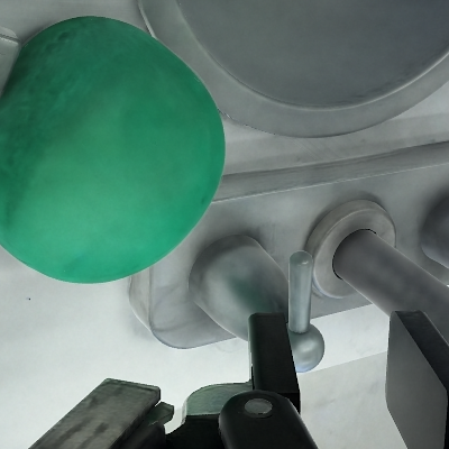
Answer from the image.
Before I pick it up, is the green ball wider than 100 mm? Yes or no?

no

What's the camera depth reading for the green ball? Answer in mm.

~189 mm

